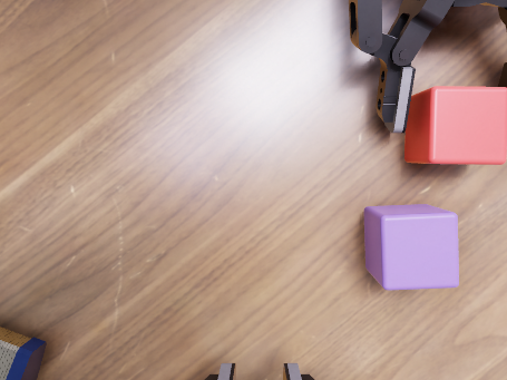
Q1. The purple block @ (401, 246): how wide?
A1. 5.2 cm

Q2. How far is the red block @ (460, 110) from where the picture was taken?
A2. 21.3 cm

